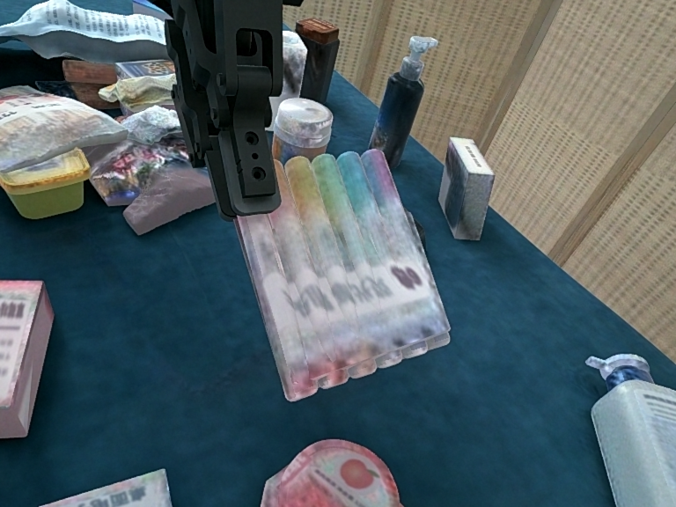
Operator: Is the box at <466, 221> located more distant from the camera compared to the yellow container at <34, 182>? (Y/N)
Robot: Y.
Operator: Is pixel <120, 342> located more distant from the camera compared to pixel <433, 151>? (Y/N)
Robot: N.
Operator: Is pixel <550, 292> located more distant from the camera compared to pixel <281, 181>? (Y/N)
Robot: Y.
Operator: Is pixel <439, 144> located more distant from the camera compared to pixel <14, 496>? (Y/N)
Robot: Y.
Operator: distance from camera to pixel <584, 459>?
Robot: Seen from the camera, pixel <584, 459> lies at a depth of 369 mm.
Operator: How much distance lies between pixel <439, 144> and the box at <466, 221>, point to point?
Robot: Pixel <439, 144> and the box at <466, 221> are 1176 mm apart.
